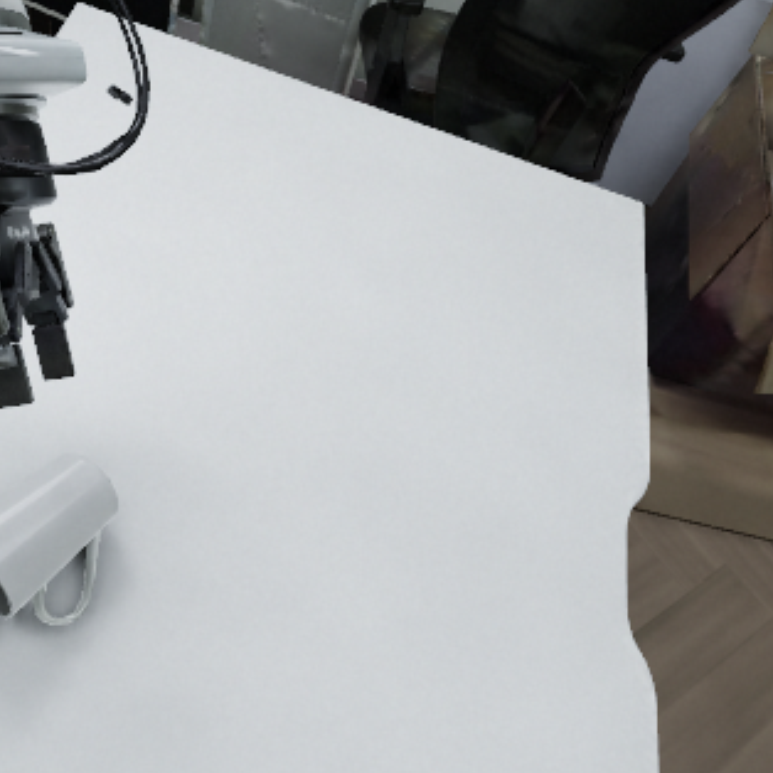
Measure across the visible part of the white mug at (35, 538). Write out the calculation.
True size ≈ 11.7 cm
Opposite edges: (5, 490), (82, 612)
Size in pixels = √((82 - 5)² + (612 - 490)²) = 144 px
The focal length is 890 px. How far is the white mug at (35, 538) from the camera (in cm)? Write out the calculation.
Depth = focal length · true size / size in pixels = 890 · 11.7 / 144 = 72.3 cm
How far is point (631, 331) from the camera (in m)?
1.105
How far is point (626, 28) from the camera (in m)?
1.437
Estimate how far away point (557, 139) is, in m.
1.561
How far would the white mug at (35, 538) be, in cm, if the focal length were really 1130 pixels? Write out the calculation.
Depth = focal length · true size / size in pixels = 1130 · 11.7 / 144 = 91.8 cm
